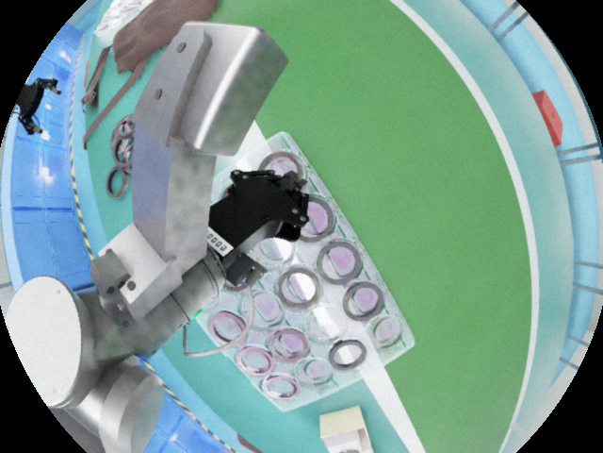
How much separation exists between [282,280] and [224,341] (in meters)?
0.13

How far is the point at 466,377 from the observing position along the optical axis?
0.938 feet

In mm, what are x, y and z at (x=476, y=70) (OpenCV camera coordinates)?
(377, -336, 263)

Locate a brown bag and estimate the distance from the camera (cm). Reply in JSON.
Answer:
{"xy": [127, 56], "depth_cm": 23.5}

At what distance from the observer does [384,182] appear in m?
0.27

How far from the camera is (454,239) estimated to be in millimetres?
275

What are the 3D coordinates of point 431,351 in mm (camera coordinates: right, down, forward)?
(226, 218, 282)

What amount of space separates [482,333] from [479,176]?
0.31 m

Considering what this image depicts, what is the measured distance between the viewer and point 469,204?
0.897ft

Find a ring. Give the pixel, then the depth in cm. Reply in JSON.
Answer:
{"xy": [268, 159], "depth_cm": 25.2}

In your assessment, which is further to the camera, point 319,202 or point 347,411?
point 347,411

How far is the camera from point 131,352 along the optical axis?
0.239 ft

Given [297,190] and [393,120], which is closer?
[297,190]

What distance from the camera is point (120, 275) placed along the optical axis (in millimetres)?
69

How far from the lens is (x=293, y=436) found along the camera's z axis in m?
0.29

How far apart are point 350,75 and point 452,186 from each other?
234 millimetres

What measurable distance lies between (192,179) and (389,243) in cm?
26.3

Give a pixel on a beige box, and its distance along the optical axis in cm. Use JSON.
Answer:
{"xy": [328, 427], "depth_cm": 25.3}

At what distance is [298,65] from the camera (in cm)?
26.6
